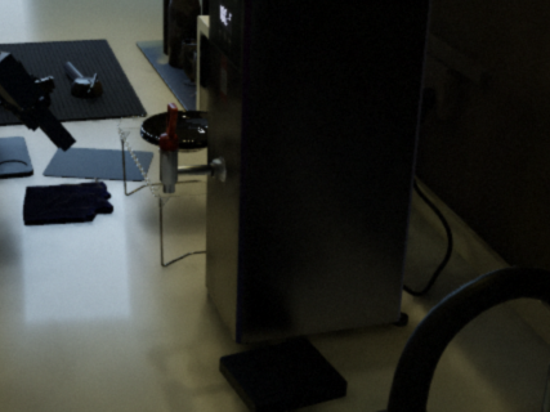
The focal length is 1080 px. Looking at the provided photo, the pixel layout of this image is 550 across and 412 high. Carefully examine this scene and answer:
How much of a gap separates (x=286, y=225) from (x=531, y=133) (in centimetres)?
41.2

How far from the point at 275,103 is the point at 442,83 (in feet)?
1.673

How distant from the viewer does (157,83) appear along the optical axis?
263.7 cm

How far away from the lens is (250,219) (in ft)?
4.868

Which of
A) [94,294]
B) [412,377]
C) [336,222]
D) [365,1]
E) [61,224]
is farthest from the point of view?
[61,224]

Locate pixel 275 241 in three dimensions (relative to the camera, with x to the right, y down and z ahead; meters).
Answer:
(0.000, 0.049, 1.511)

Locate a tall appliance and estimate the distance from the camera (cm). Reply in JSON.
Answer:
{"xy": [287, 273], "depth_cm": 154.0}

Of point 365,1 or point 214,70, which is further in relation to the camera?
point 214,70

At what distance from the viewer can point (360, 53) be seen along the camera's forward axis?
4.693 ft

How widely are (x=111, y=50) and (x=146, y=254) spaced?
3.754ft

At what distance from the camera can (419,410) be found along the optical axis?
91.0 centimetres

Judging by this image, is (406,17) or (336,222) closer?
(406,17)

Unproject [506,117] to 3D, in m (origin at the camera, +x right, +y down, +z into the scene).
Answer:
(0.362, -0.138, 1.694)

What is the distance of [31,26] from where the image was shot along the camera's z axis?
9.977ft

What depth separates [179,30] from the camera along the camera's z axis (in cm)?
266.7

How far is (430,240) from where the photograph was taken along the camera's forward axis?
6.282 feet

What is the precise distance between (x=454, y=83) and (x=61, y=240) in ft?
2.363

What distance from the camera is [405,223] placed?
156.7 centimetres

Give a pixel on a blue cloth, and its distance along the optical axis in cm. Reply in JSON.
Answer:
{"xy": [71, 209], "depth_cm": 193.9}

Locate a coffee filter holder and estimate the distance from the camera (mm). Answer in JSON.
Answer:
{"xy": [89, 85], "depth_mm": 2488}
